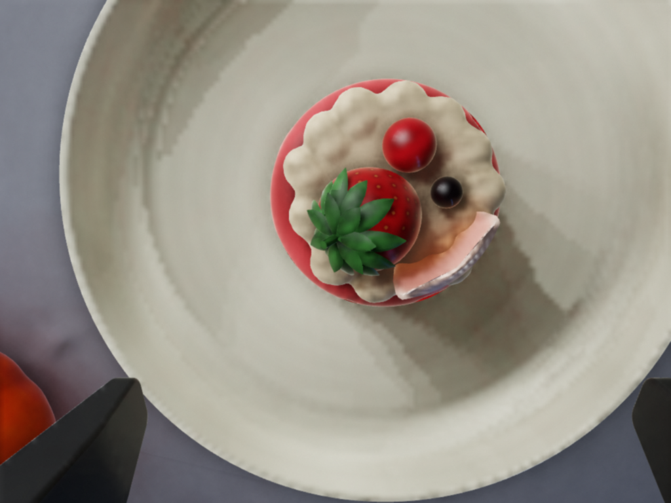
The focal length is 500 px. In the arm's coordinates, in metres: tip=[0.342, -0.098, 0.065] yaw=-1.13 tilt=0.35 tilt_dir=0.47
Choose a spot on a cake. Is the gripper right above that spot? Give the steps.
Cake: pixel (358, 215)
Spot straight below the gripper: (365, 286)
Error right in the picture ~ -0.005 m
Error up in the picture ~ 0.031 m
Picture right, in the arm's axes = (cos(yaw), sin(yaw)) = (cos(-1.13), sin(-1.13)) = (0.427, -0.904)
Picture up, in the arm's axes = (-sin(yaw), cos(yaw)) = (0.904, 0.427)
Move = error right * picture right + error up * picture up = -0.005 * (0.427, -0.904) + 0.031 * (0.904, 0.427) = (0.026, 0.018) m
Goal = tip + move = (0.342, -0.098) + (0.026, 0.018) = (0.368, -0.080) m
Distance to move = sqrt(0.026**2 + 0.018**2) = 0.032 m
Lined up (within 0.02 m)? 0.032 >= 0.02, so no
